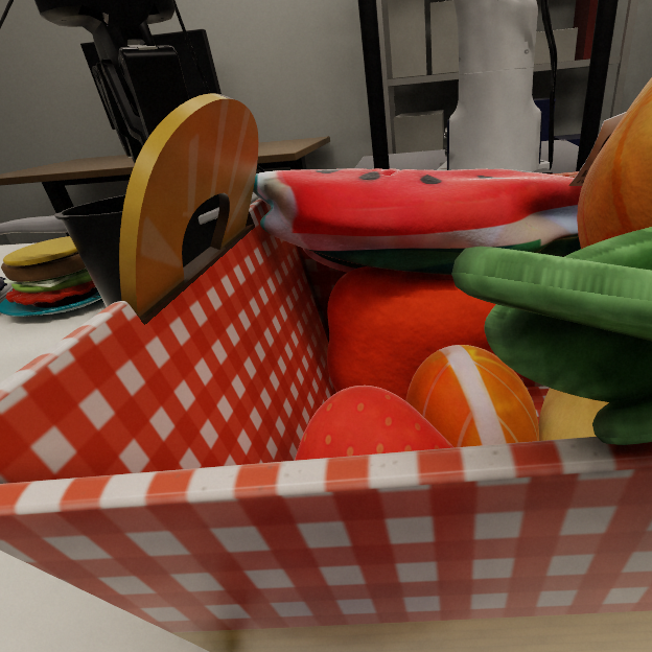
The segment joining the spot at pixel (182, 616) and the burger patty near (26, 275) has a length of 40cm.
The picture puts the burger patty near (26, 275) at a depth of 40cm.
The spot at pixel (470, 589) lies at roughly 6cm from the camera.
